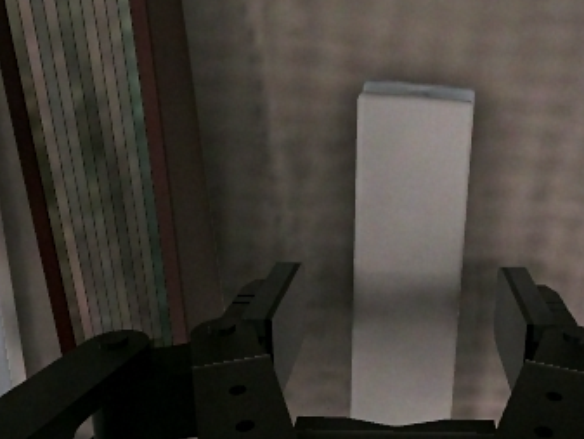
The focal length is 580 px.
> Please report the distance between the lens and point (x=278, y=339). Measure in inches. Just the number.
5.1
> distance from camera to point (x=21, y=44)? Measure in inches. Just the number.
5.6
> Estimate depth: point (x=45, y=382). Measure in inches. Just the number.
4.1
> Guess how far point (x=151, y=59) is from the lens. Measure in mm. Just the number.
142
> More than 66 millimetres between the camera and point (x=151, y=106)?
yes
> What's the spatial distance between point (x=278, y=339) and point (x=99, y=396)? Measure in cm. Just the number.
3.9
